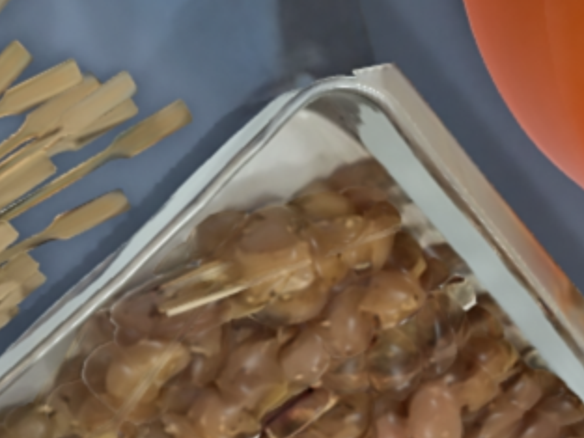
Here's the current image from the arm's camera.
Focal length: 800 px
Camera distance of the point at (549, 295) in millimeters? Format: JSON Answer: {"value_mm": 299}
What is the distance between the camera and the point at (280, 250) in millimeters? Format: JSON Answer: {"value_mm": 307}
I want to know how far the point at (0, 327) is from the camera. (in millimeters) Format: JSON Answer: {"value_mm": 320}
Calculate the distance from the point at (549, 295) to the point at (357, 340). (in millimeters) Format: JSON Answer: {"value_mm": 73}
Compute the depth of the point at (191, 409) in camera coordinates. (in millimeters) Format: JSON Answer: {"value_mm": 319}
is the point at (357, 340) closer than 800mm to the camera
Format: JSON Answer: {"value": true}
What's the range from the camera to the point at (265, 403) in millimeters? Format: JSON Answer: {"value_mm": 329}
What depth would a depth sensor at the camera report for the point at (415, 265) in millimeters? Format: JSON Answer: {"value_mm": 325}
